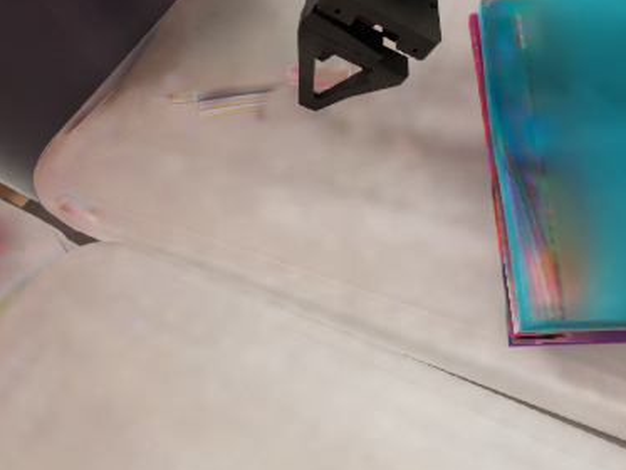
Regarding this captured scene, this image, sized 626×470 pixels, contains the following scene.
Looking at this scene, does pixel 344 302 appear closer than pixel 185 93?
Yes

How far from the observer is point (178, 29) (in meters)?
0.34

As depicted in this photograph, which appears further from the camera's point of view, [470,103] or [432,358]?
[470,103]

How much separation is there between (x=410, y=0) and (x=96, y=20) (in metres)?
0.32

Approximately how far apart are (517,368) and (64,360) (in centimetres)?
23.9

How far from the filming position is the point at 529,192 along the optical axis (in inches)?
6.62

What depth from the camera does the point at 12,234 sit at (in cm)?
28.3

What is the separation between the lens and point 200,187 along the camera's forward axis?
25.6 centimetres

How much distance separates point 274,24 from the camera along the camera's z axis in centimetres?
32.8

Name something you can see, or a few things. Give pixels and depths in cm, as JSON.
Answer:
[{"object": "red notebook", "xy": [497, 197], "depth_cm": 18.5}, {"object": "teal notebook", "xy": [620, 94], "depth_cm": 17.9}]

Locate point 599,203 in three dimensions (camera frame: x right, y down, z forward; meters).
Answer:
(0.122, -0.015, 0.160)

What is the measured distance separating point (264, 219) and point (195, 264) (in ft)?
0.19

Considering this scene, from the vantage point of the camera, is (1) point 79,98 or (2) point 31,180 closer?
(1) point 79,98

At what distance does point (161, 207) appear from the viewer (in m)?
0.26

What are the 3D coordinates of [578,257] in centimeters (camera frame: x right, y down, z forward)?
(10.6, 0.8, 15.3)

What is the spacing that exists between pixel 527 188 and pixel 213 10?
336 millimetres

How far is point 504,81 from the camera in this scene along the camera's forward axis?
19.6cm

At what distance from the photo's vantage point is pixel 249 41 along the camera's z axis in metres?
0.32
